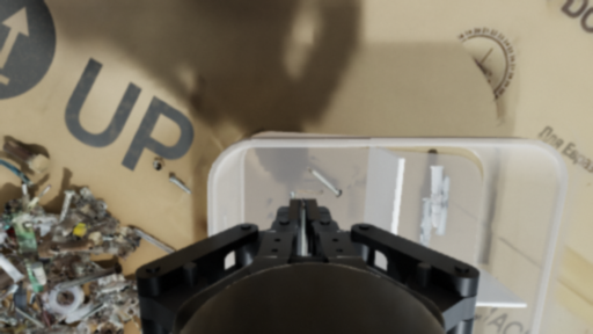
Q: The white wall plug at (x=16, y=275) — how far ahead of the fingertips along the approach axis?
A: Depth-wise, along the approach, the white wall plug at (x=16, y=275) lies in front of the fingers by 1.7 cm.
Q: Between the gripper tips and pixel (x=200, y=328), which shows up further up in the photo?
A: In the photo, the gripper tips appear further up.
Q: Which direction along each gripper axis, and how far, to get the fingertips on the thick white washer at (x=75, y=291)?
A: The gripper-frame move from the fingertips to the thick white washer at (x=75, y=291) is 16.2 cm to the left, 6.7 cm down and 2.9 cm forward.
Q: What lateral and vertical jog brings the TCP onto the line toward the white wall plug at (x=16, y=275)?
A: Relative to where the gripper currently aims, the white wall plug at (x=16, y=275) lies 19.2 cm to the left and 4.7 cm down.
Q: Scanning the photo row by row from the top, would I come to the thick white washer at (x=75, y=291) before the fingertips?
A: No.
